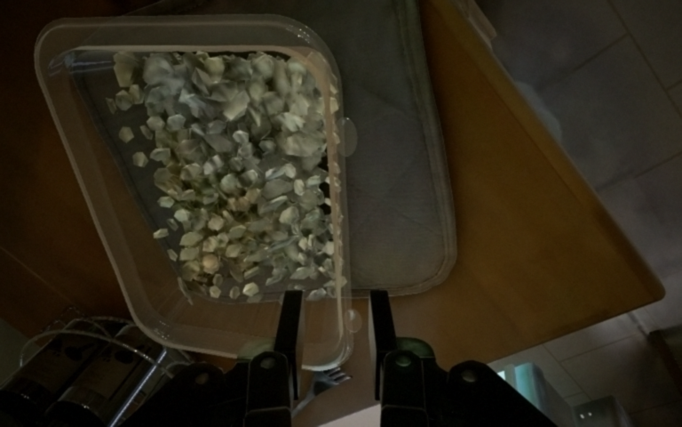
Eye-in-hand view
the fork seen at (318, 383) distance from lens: 0.38 metres
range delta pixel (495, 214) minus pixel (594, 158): -0.84 metres
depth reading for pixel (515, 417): 0.11 metres
